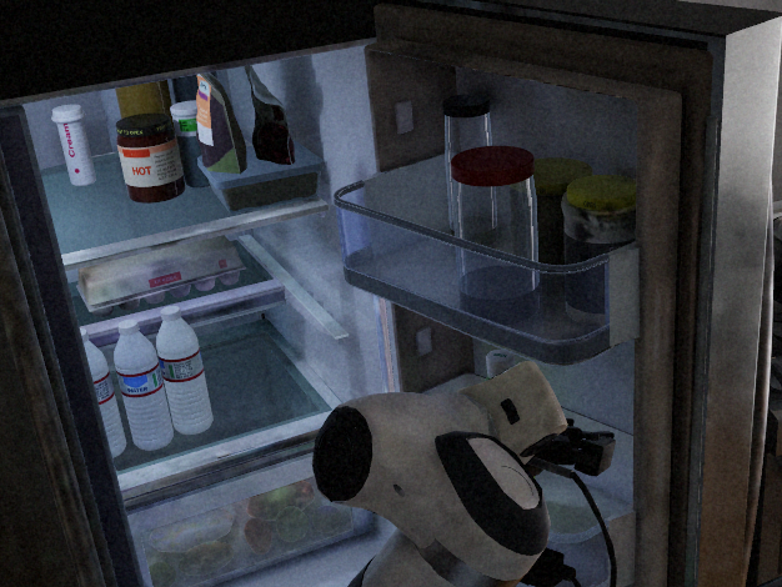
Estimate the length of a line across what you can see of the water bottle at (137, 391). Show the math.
Actual size ≈ 5.9 cm
Endpoints: (122, 395), (163, 386)
Size in the image = √((163 - 122)² + (395 - 386)²) = 42 px
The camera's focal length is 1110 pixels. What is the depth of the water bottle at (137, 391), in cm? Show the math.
Depth = focal length · actual size / size in the image = 1110 · 5.9 / 42 = 155.9 cm
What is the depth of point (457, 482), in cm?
77.4
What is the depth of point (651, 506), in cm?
112.0
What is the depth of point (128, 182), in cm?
155.8
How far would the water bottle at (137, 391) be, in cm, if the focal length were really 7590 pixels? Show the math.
Depth = focal length · actual size / size in the image = 7590 · 5.9 / 42 = 1066.2 cm
